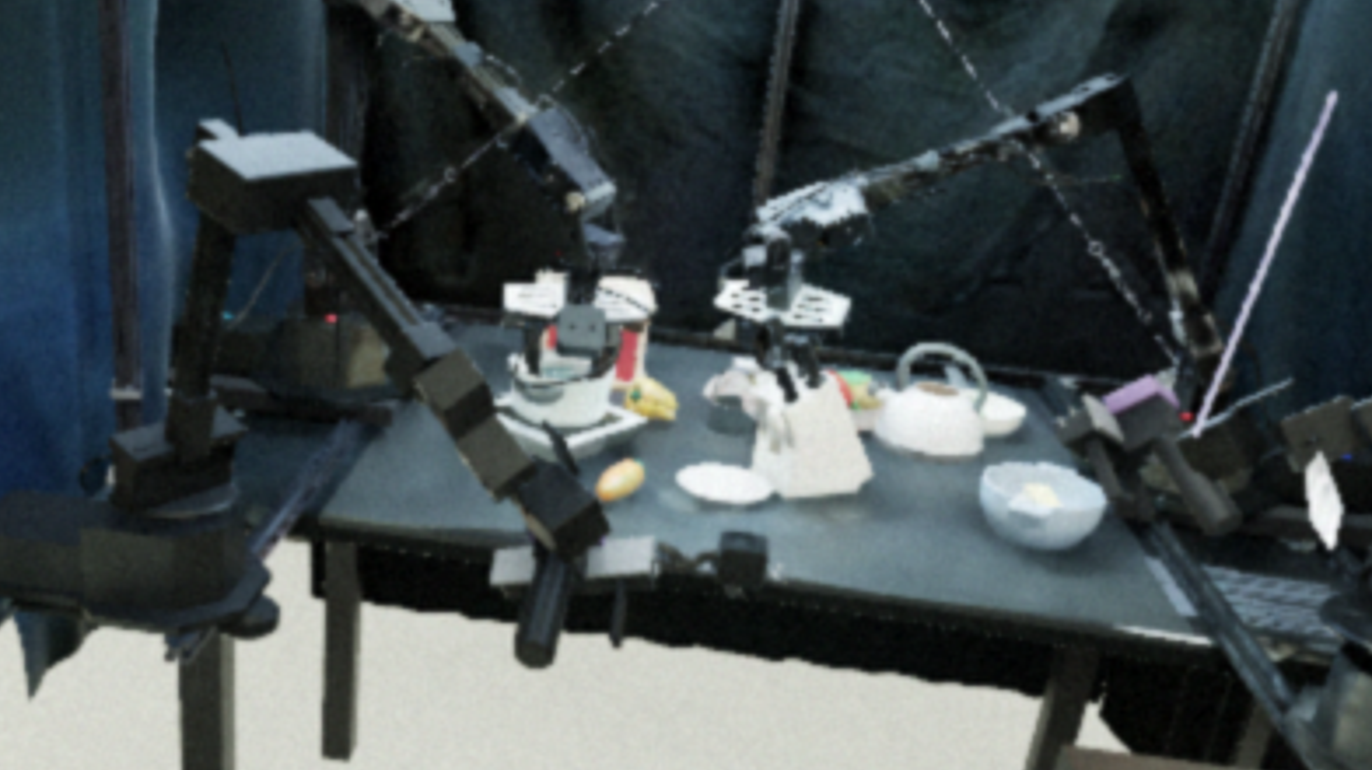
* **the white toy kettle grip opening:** 0.11 m.
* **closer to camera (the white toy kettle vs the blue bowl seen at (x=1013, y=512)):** The blue bowl.
